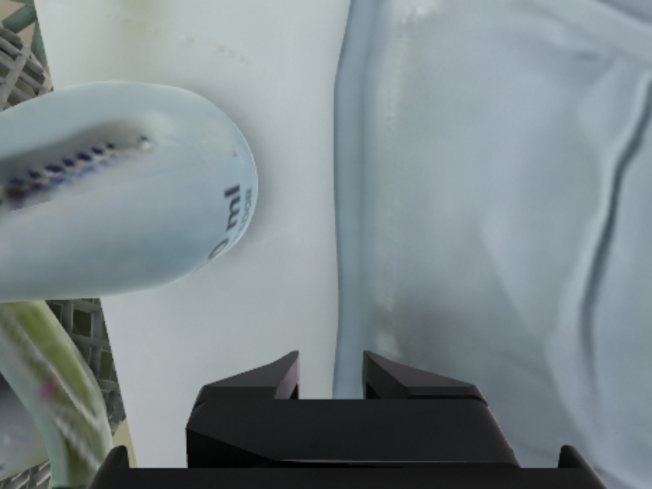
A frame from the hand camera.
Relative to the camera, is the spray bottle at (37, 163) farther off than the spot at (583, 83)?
no
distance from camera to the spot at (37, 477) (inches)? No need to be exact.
From the lens, the spot at (37, 477) is about 21 in away.
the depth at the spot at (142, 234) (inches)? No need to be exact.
From the viewpoint of this photo, the spot at (142, 234) is 6 in away.
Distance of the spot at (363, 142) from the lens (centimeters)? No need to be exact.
The distance from the camera to the spot at (363, 142) is 20 cm.
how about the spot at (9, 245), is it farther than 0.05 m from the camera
yes
